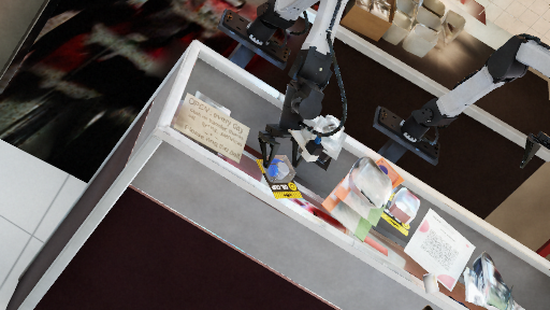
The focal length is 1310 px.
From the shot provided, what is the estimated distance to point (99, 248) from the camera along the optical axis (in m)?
3.328

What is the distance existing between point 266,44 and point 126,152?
0.473 m

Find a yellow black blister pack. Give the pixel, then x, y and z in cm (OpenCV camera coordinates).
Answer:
[403, 202], at (32.5, 12.1, 330.6)

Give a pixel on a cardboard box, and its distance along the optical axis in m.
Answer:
[358,14], 3.901 m

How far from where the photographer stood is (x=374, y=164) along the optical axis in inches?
127.73

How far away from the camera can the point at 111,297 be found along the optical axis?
3.431 metres

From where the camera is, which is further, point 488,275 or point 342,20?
point 342,20

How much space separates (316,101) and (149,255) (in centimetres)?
63.1

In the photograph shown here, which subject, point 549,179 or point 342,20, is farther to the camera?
point 549,179

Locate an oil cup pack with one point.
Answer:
(280, 166)

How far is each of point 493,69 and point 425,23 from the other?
33.94 inches

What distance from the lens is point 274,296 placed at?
130.80 inches

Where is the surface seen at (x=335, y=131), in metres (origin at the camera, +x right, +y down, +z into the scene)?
(0.141, -0.054, 3.032)

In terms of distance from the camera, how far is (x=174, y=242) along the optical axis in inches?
128.72

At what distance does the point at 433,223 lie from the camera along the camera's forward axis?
3.400m

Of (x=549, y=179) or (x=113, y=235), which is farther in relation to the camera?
(x=549, y=179)

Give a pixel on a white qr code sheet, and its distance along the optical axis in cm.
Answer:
(431, 243), 333.9 cm

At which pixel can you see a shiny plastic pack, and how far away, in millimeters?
(495, 284), 3293 millimeters

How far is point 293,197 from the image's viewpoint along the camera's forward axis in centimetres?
315.2

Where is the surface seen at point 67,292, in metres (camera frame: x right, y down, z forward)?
(-0.548, 0.361, 3.448)

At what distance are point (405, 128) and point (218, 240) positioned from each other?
2.135 ft

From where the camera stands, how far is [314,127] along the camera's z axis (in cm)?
329.7
